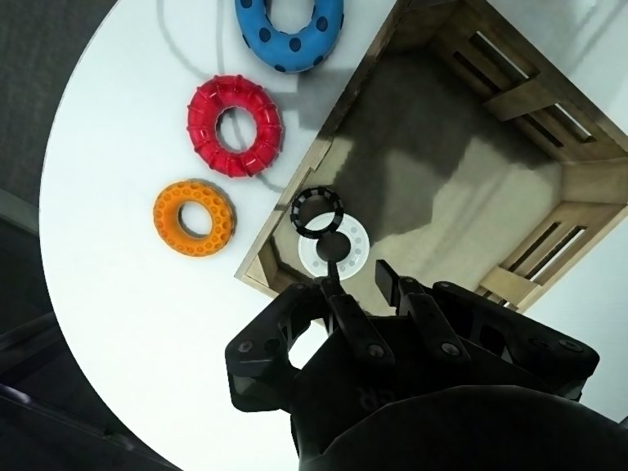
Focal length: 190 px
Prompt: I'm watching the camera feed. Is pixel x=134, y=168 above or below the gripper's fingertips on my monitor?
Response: Above

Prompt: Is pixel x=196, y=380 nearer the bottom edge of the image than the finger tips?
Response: Yes

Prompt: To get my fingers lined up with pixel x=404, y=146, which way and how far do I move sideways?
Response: Right by 6.2 centimeters

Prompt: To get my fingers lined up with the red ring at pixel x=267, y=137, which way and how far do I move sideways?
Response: Left by 8.3 centimeters

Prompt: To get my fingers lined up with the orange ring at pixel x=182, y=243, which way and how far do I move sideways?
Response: Left by 18.7 centimeters

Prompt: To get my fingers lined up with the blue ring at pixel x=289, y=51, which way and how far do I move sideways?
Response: Left by 5.9 centimeters

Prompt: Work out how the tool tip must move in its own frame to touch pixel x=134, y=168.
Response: Left by 24.4 centimeters, up by 8.7 centimeters, forward by 7.5 centimeters

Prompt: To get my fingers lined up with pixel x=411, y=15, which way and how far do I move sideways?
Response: Right by 3.8 centimeters

